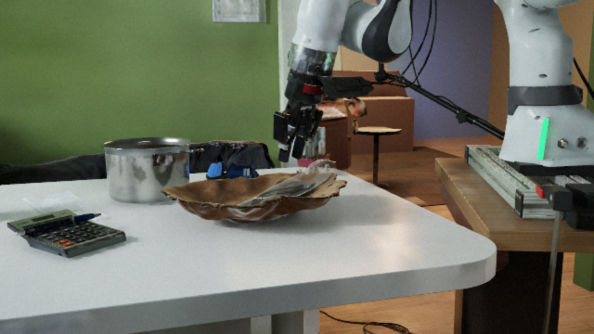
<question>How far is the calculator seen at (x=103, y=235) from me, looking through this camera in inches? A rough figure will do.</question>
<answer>34</answer>
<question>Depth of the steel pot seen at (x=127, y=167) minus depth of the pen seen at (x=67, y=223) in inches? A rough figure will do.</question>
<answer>8</answer>
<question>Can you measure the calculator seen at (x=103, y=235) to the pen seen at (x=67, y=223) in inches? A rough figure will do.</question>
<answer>3</answer>
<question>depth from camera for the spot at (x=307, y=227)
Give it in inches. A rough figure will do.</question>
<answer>37</answer>
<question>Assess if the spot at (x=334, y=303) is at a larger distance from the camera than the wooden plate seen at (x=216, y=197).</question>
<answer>no</answer>
